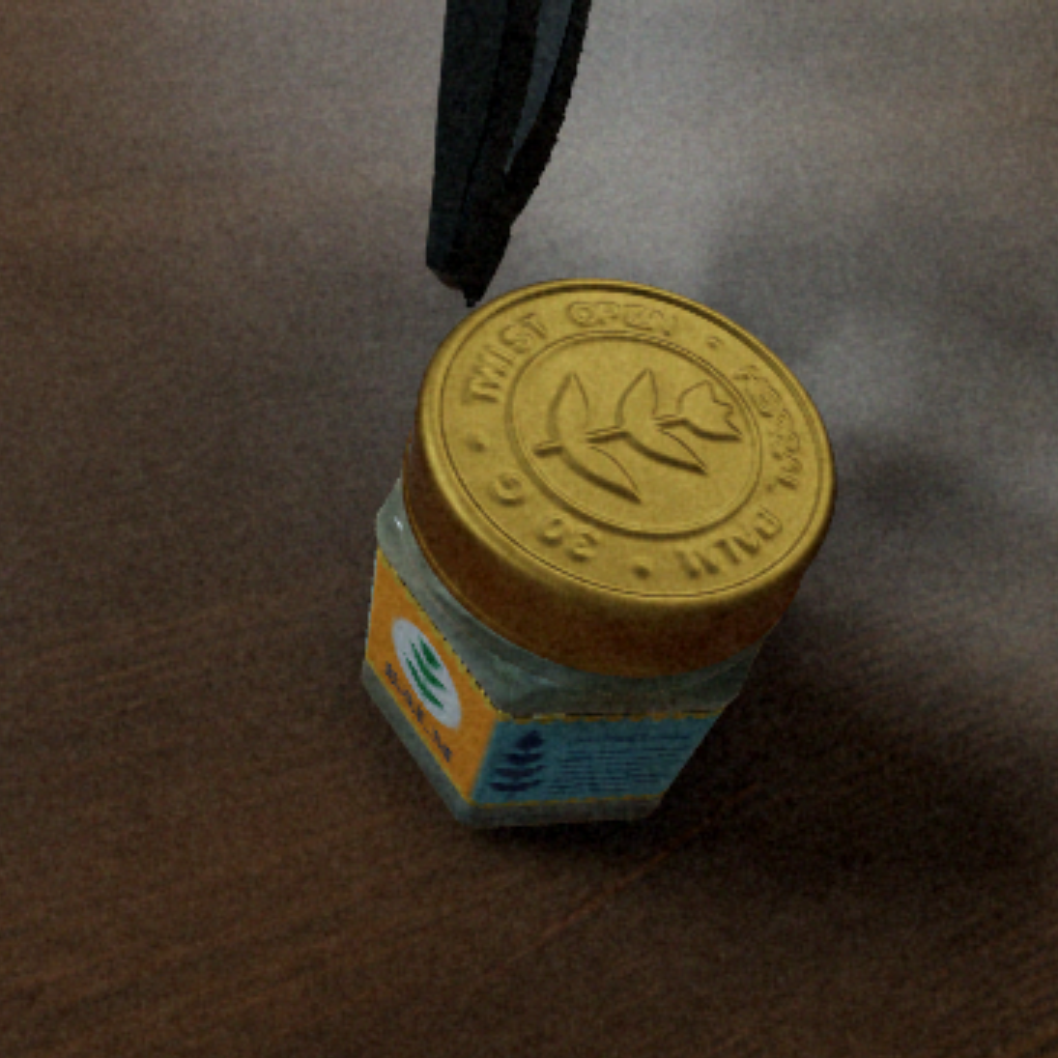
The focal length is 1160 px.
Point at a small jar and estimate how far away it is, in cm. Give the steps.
Location: (627, 734)
Endpoints: (368, 621), (692, 754)
Apparent size = √((692 − 368)² + (754 − 621)²) = 350 px
Actual size ≈ 3.7 cm
Distance from the camera = focal length × actual size ÷ apparent size = 1160 × 3.7 ÷ 350 = 12.3 cm
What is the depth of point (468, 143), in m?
0.120
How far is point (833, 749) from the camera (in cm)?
15.2
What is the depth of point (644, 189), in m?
0.202
